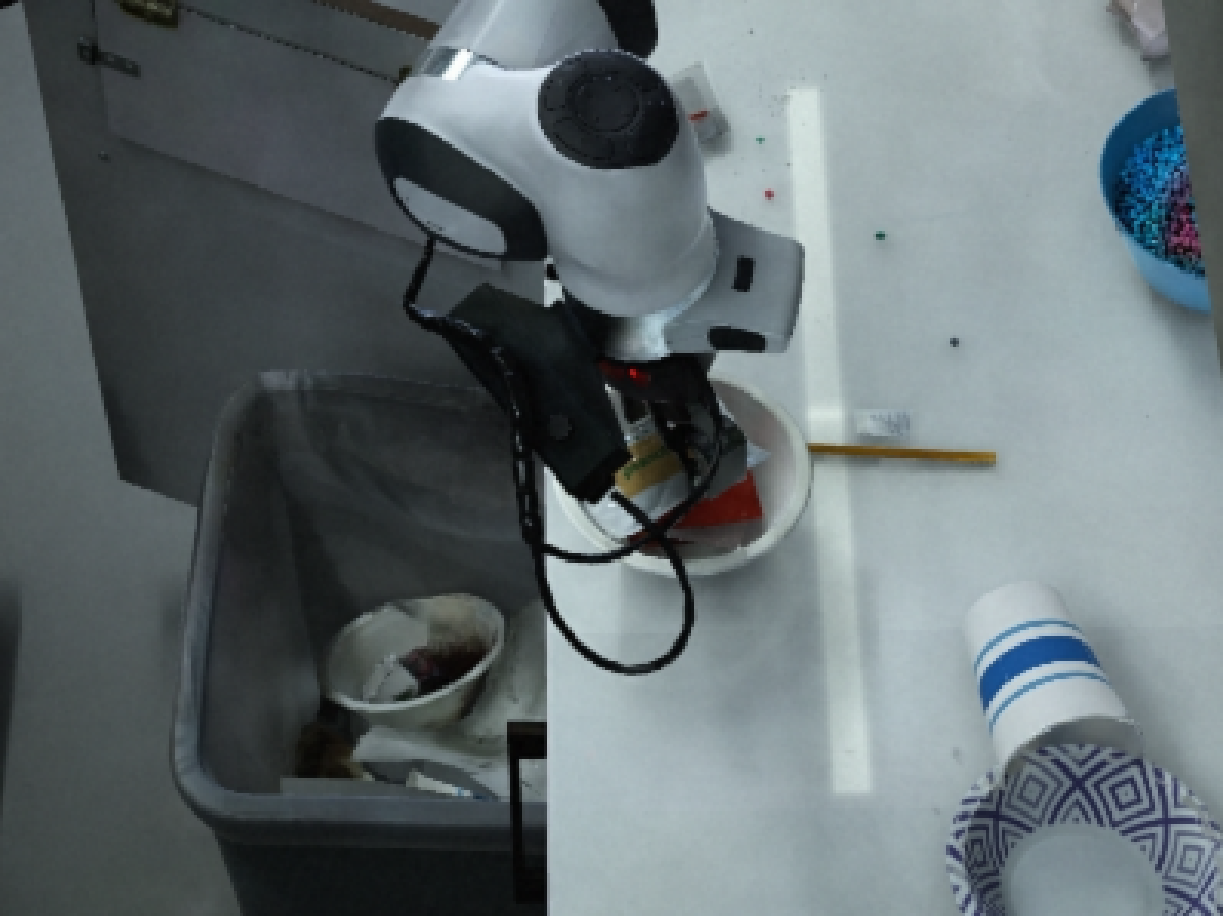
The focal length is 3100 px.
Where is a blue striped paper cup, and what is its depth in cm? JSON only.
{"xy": [1012, 640], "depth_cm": 179.3}
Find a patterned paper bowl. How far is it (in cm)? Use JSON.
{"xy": [1132, 862], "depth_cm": 179.1}
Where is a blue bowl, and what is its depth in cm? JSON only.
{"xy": [1141, 121], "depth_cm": 204.3}
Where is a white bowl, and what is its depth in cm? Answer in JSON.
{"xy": [422, 640], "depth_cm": 253.1}
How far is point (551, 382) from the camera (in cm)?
166.9
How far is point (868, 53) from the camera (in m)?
2.144
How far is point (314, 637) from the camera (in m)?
2.554
